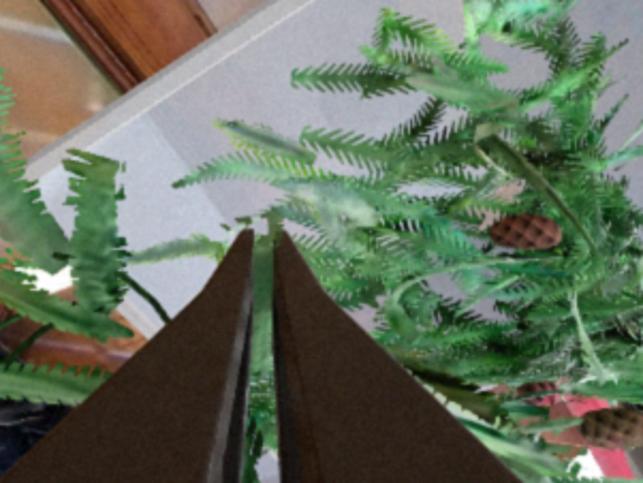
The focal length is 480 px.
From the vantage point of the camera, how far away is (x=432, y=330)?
221mm

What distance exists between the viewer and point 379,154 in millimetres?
200

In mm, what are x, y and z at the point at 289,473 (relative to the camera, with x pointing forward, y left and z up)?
(93, 7, -42)

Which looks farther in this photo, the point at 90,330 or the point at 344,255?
the point at 344,255

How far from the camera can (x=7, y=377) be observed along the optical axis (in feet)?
0.396

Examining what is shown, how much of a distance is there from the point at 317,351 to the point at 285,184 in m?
0.110

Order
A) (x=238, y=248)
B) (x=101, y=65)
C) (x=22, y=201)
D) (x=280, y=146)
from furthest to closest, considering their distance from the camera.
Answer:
(x=101, y=65) → (x=280, y=146) → (x=22, y=201) → (x=238, y=248)

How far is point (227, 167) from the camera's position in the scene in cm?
18.3

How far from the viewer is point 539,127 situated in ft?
0.704

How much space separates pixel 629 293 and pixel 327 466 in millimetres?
187

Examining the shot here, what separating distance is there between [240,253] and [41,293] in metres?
0.071

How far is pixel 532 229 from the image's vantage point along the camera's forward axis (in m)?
0.195

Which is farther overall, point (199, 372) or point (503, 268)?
point (503, 268)

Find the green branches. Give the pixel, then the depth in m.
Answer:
[624,300], 0.200 m

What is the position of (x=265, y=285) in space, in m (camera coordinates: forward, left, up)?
(0.107, 0.013, -0.009)

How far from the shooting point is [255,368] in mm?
135

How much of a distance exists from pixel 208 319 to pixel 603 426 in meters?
0.192

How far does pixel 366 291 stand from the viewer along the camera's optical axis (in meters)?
0.204
